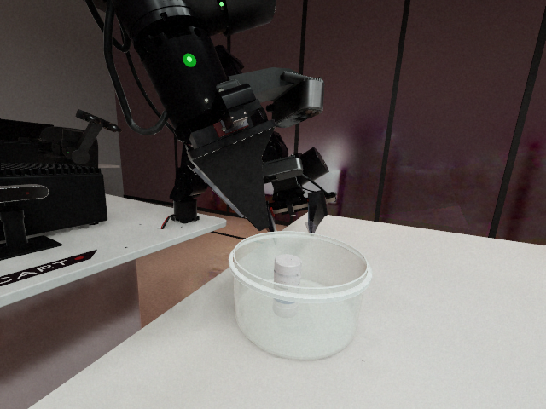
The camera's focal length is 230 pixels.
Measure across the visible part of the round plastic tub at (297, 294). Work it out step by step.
Actual span ≈ 12.6 cm
Edge pixels: (233, 279), (360, 310)
Span in pixels = sqrt((360 - 233)^2 + (310 - 279)^2) = 131 px
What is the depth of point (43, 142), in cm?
96.3
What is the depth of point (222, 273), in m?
0.358
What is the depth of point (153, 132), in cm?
18.1
